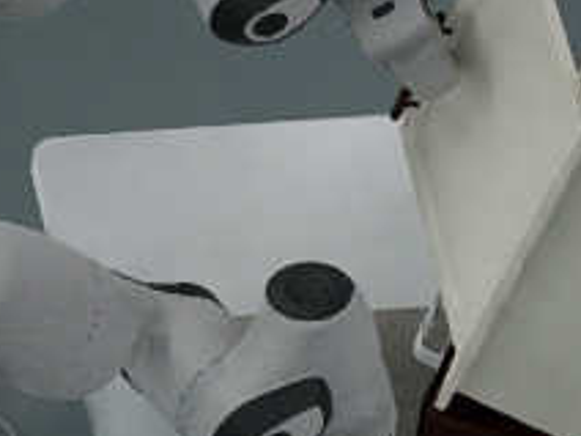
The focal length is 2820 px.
Measured from the camera, the point at (272,138) is 3.11 m away.
The real-world distance between the point at (511,272) and the point at (237,426) is approximately 0.31 m.
The range from the camera to the point at (130,86) is 4.34 m.
Between the point at (360,278) and the point at (511,272), the one that comes first in depth is the point at (511,272).
Straight-line distance, the point at (195,377) to the point at (360,278): 0.77 m.
Judging by eye, the point at (127,390) is 2.84 m from the camera.
